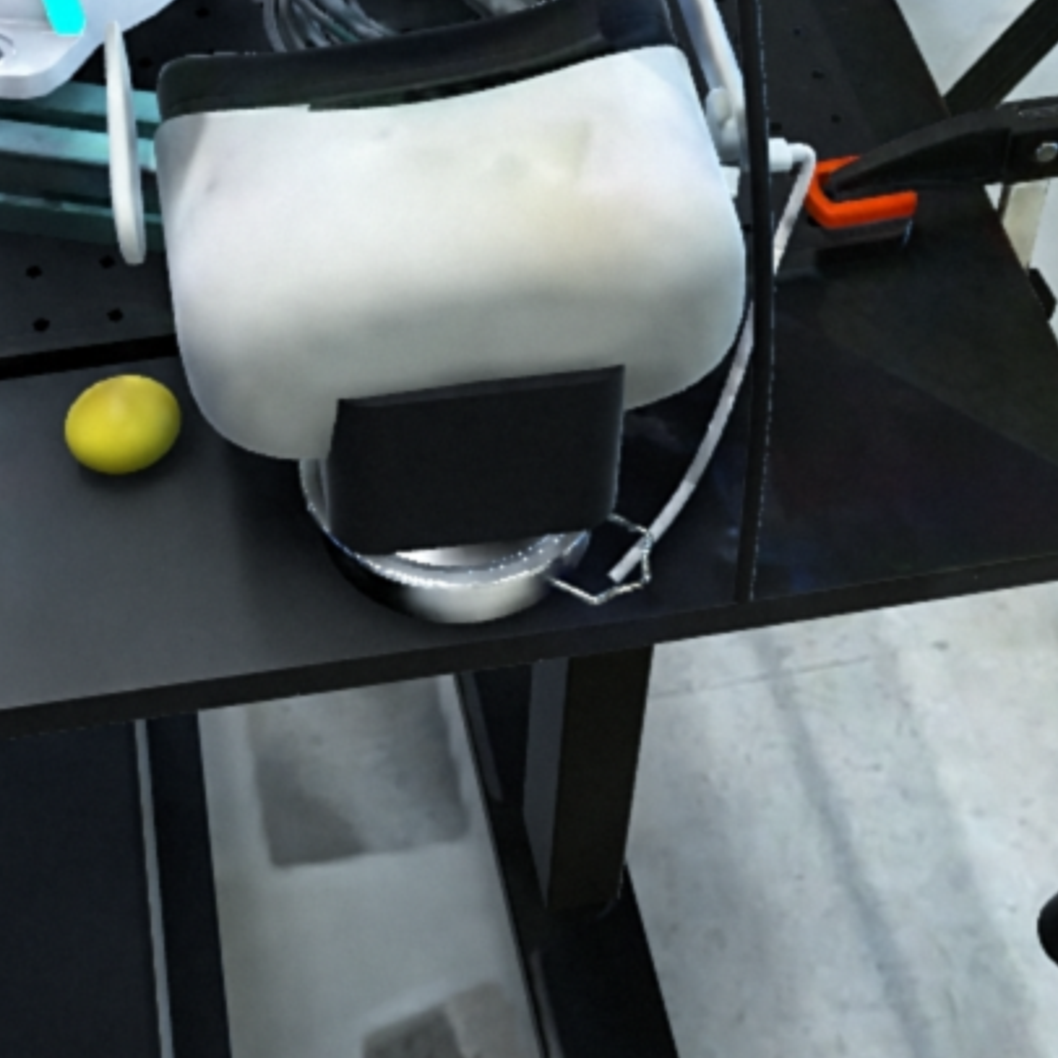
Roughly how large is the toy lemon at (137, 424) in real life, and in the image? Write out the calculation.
Physical size ≈ 3.6 cm
Opposite edges: (65, 424), (179, 424)
Apparent size = 179 − 65 = 114 px
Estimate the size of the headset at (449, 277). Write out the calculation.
Physical size ≈ 16.1 cm
Opposite edges: (177, 343), (734, 209)
Apparent size = √((734 − 177)² + (343 − 209)²) = 573 px
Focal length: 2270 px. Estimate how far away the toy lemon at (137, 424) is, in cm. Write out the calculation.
Depth = focal length × physical size ÷ apparent size = 2270 × 3.6 ÷ 114 = 71.7 cm
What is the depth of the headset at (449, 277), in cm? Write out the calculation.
Depth = focal length × physical size ÷ apparent size = 2270 × 16.1 ÷ 573 = 63.8 cm
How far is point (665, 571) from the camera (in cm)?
73.9
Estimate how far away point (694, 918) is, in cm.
146.8
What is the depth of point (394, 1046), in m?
1.404
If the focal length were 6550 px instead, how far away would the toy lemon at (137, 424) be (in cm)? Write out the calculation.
Depth = focal length × physical size ÷ apparent size = 6550 × 3.6 ÷ 114 = 206.8 cm
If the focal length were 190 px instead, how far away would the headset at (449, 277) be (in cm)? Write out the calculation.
Depth = focal length × physical size ÷ apparent size = 190 × 16.1 ÷ 573 = 5.3 cm
